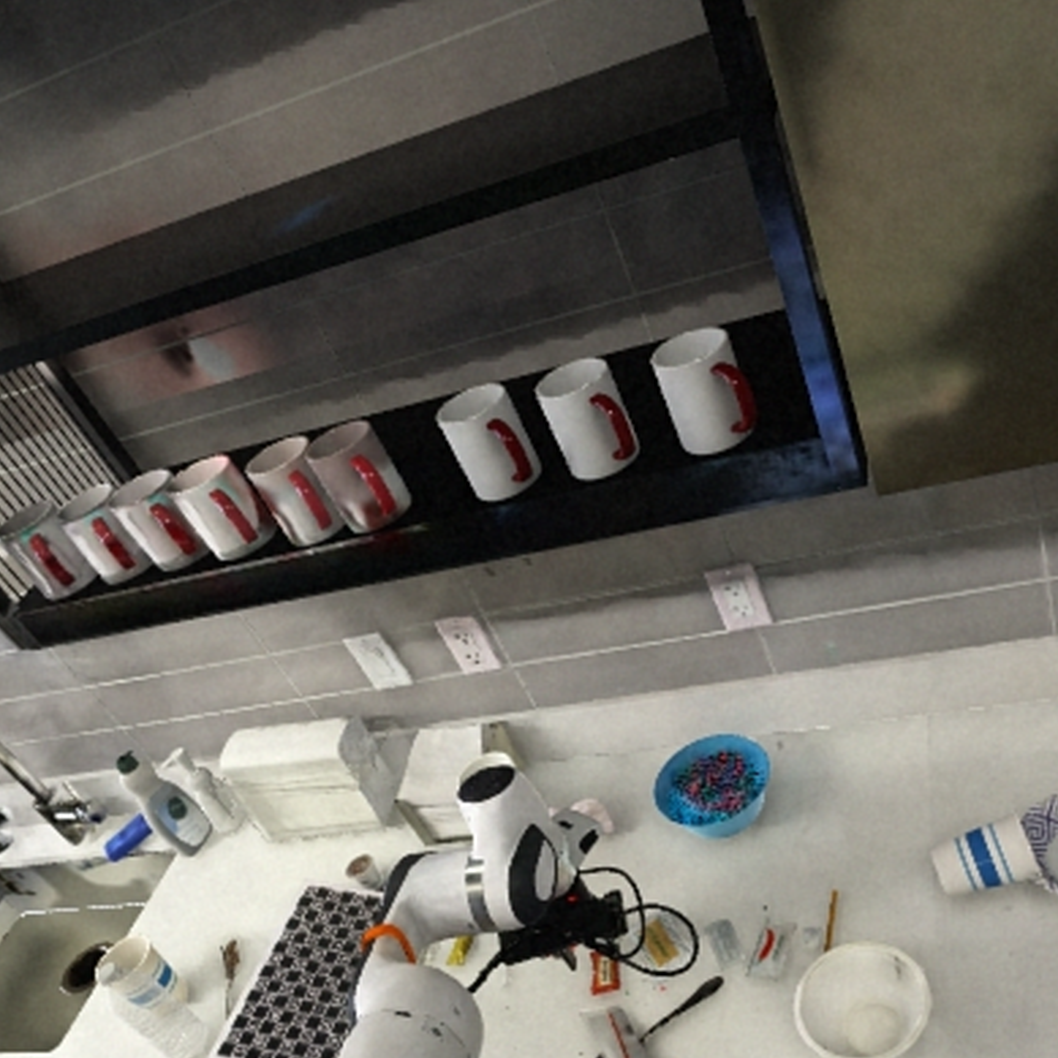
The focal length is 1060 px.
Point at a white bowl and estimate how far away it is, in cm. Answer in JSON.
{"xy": [893, 999], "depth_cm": 124.2}
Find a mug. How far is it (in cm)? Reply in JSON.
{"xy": [689, 384], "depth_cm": 95.9}
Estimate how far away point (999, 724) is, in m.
1.515
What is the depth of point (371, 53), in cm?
109.5
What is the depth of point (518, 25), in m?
1.057
